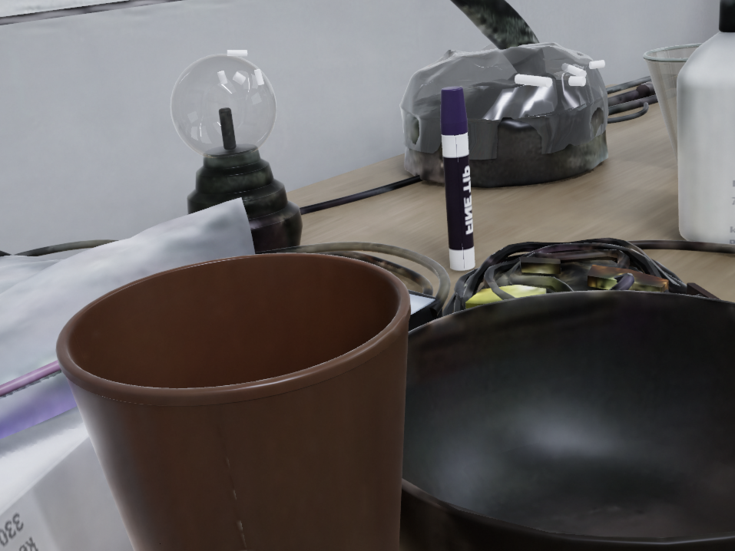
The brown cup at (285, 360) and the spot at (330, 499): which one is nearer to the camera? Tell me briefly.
Going with the spot at (330, 499).

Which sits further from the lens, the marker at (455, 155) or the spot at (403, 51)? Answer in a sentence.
The spot at (403, 51) is further away.

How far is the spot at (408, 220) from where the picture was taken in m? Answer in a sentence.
Its depth is about 0.749 m.

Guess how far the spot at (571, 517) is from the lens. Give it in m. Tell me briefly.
0.341 m, roughly.

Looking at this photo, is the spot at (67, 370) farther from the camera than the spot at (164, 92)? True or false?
False.

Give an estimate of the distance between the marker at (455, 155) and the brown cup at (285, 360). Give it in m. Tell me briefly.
roughly 0.350 m

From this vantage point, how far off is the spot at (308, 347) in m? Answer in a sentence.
That's 0.265 m.

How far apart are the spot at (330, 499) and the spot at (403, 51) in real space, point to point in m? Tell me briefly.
Close to 0.870 m.

